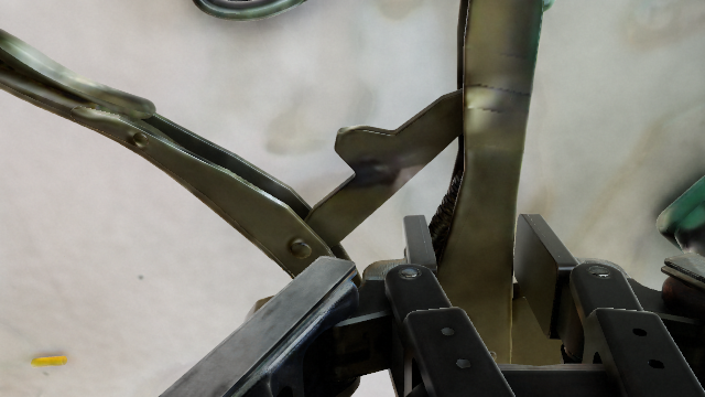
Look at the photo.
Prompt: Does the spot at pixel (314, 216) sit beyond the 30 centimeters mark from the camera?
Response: No

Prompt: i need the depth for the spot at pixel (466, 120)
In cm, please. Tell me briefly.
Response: Depth: 13 centimeters.

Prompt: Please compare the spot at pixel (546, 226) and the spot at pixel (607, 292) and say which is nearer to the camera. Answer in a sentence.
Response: The spot at pixel (607, 292) is closer.

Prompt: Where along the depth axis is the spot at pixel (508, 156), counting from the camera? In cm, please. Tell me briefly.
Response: Looks like 14 centimeters.

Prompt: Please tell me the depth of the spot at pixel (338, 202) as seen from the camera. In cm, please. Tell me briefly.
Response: Around 15 centimeters.

